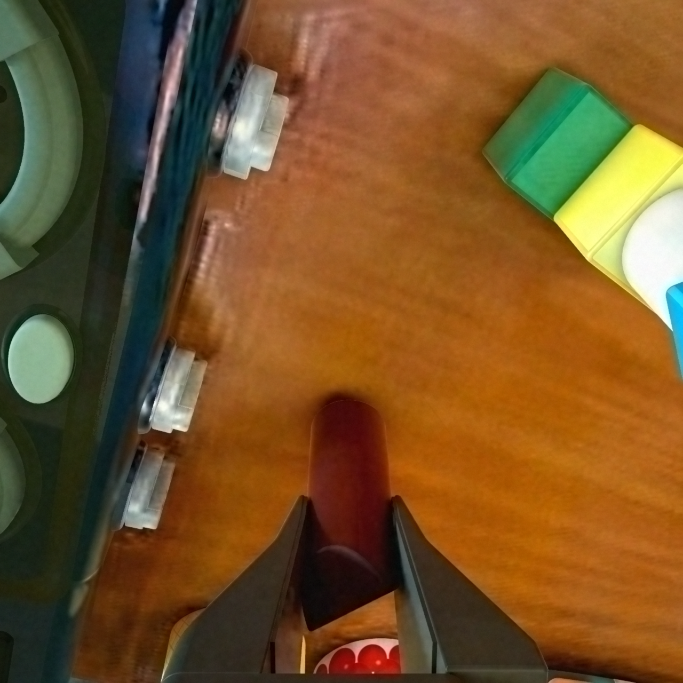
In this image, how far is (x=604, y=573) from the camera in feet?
0.97

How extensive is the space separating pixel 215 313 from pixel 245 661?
121 mm

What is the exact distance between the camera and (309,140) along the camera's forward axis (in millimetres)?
192

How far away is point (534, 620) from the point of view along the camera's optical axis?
313 mm

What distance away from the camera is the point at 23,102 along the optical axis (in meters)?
0.14

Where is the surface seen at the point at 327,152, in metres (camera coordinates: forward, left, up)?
(0.194, 0.004, 0.057)

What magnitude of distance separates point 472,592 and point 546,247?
0.11 metres

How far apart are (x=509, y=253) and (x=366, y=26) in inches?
3.27

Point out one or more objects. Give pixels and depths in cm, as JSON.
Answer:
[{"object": "yellow cube", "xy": [607, 225], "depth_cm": 14.8}, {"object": "stove knob", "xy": [182, 391], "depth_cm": 20.4}, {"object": "dark red cylinder", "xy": [363, 547], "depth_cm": 17.7}, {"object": "pale stove button", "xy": [46, 357], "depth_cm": 17.7}]

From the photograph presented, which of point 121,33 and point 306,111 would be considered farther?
point 306,111

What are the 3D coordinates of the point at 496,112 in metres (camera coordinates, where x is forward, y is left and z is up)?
(0.189, -0.045, 0.067)

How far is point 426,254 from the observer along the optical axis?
0.21 meters

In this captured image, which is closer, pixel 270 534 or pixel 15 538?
pixel 15 538

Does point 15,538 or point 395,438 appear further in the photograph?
point 395,438

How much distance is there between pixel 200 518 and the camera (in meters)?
0.27

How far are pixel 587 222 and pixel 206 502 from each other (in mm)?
187

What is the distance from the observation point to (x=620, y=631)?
319 millimetres

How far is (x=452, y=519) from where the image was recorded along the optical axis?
27.6 centimetres
